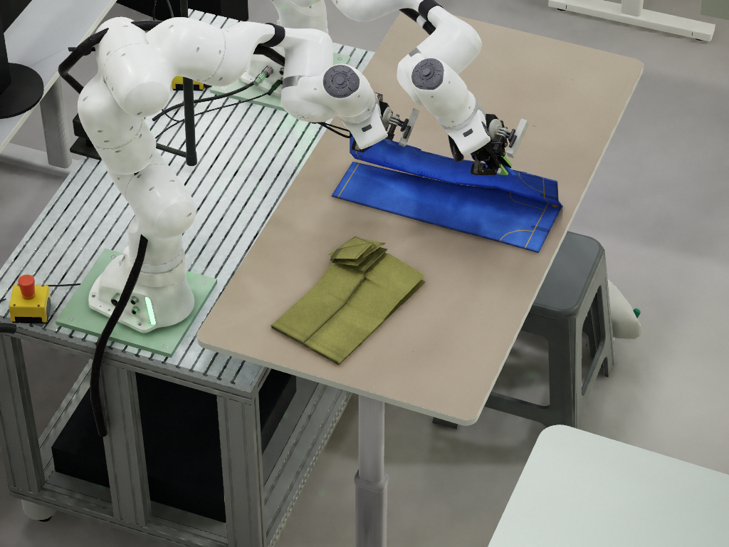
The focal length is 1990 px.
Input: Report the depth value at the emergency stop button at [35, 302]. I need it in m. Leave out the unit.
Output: 4.2
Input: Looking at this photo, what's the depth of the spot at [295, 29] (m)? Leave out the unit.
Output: 3.9
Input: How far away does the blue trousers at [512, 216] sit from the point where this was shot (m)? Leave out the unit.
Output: 4.2
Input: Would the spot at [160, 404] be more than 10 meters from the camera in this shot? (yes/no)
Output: No.
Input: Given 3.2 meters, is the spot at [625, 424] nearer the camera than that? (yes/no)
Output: No.
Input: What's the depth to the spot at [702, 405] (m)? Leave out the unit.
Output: 5.1
